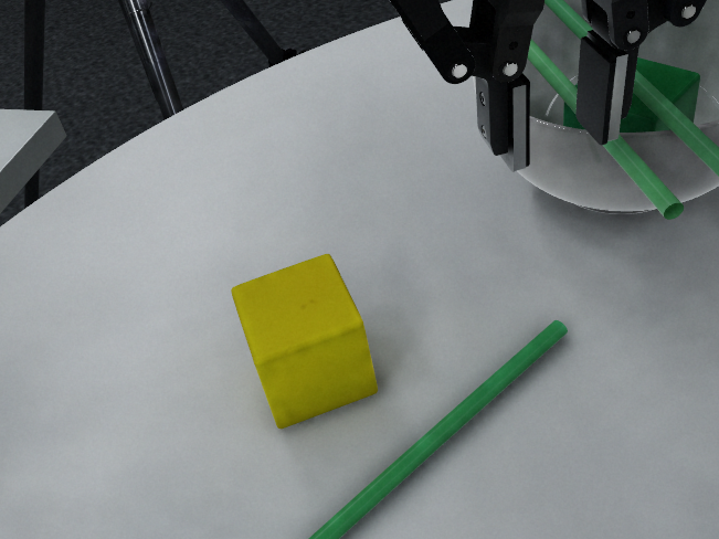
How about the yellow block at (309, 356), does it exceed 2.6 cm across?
Yes

